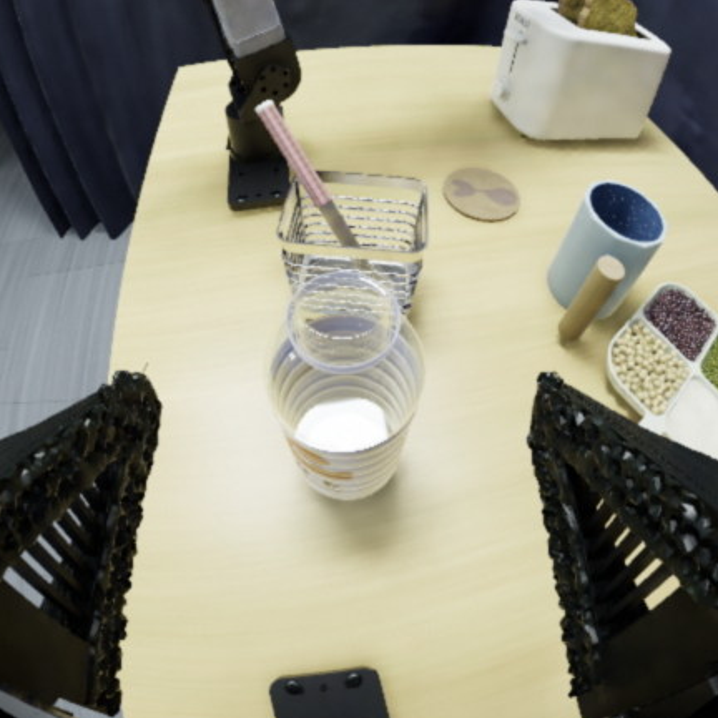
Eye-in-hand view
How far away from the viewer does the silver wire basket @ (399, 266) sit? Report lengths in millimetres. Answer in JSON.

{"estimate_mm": 410}

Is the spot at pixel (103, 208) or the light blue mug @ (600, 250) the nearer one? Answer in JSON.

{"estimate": "light blue mug @ (600, 250)"}

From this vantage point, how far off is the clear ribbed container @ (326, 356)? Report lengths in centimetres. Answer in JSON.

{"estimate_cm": 15.5}

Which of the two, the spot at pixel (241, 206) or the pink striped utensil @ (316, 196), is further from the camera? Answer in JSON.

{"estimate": "spot at pixel (241, 206)"}

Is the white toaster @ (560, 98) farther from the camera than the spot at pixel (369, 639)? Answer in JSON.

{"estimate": true}

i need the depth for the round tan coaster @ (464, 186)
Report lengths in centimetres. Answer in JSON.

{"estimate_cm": 46.6}

